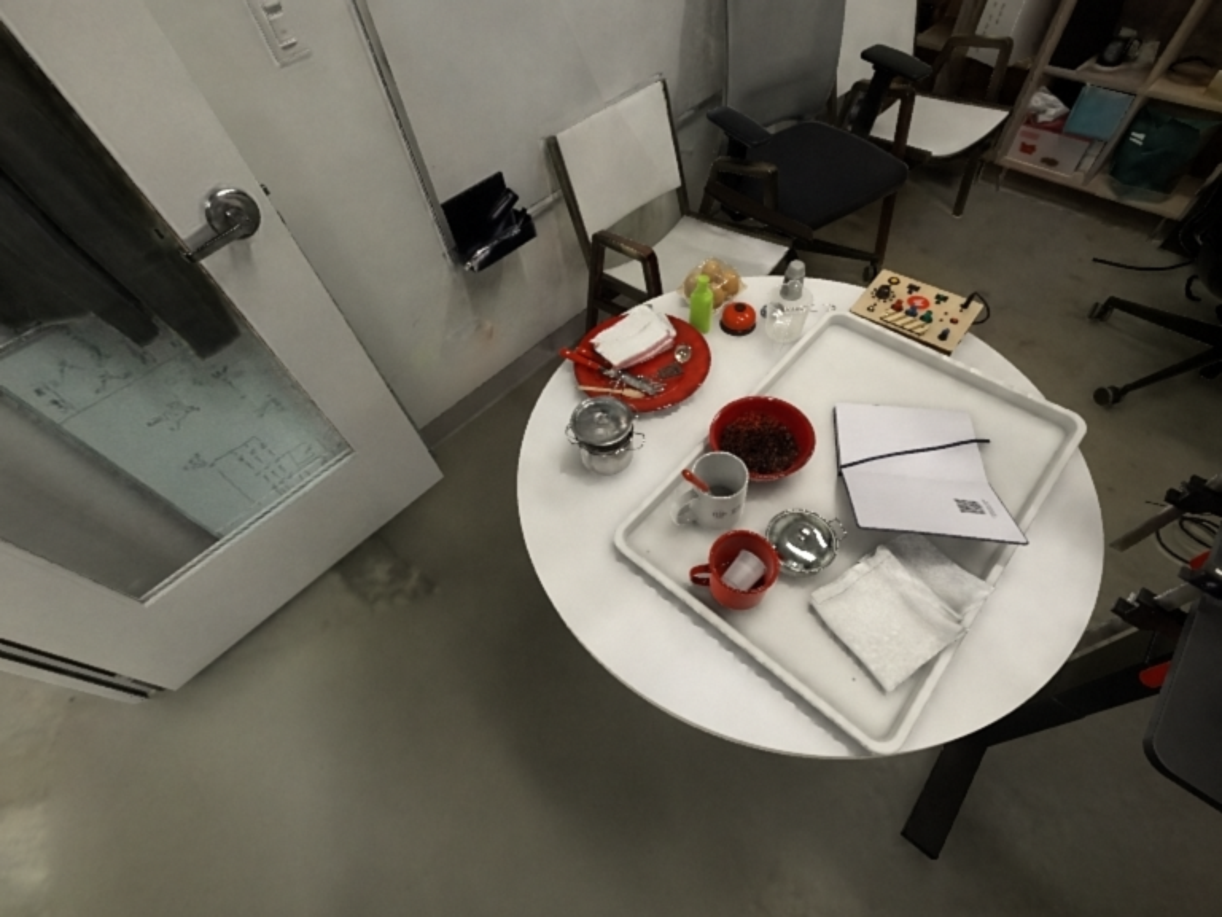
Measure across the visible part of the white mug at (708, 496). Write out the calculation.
True size ~ 11.6 cm
Edge pixels: (704, 526), (716, 452)
Size in the image = sqrt((716 - 704)**2 + (526 - 452)**2) = 75 px
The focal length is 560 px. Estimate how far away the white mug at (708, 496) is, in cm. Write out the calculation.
Depth = focal length * true size / size in the image = 560 * 11.6 / 75 = 86.6 cm
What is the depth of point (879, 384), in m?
0.99
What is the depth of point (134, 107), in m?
0.86
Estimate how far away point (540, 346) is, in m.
2.05
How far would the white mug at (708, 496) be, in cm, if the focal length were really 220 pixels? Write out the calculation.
Depth = focal length * true size / size in the image = 220 * 11.6 / 75 = 34.0 cm
